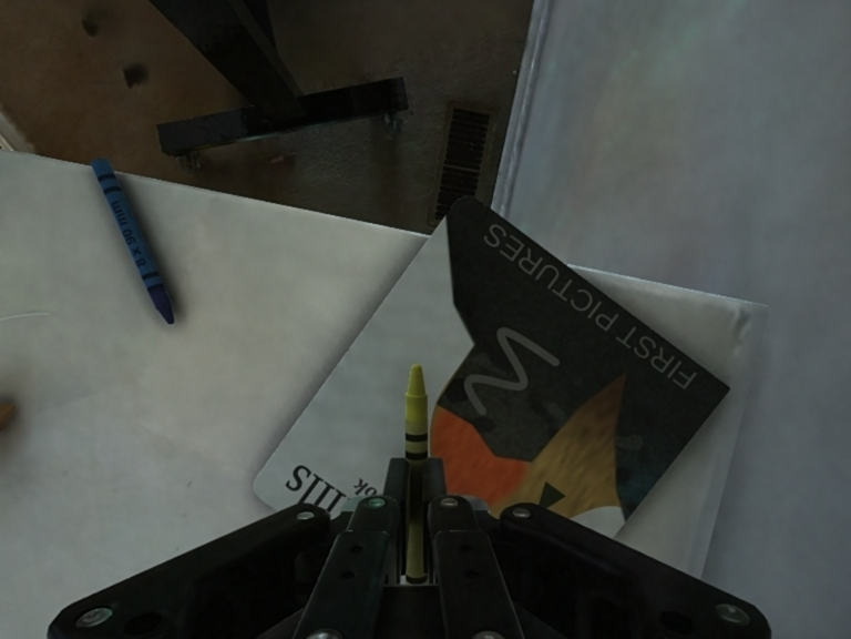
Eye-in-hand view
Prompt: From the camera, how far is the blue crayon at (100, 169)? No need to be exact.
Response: About 23 centimetres

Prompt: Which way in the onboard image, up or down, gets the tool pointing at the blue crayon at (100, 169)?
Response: Up

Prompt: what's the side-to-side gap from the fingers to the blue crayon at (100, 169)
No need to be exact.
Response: Left: 15 centimetres

